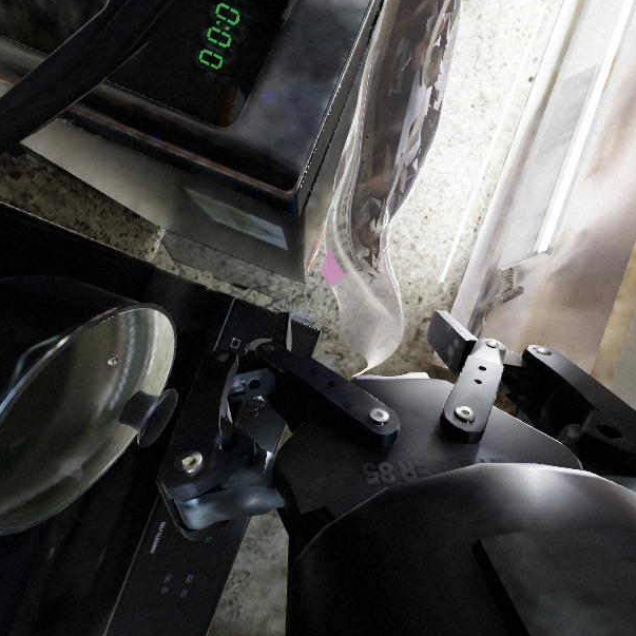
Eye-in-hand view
From the lens, the glass pot lid at (38, 458) is about 6.9 inches away.
Pixel (521, 370) sits 4.4 inches from the camera.
The camera sees pixel (565, 544) at a depth of 1.1 inches.
From the look of it, pixel (92, 506) is 15.3 inches from the camera.
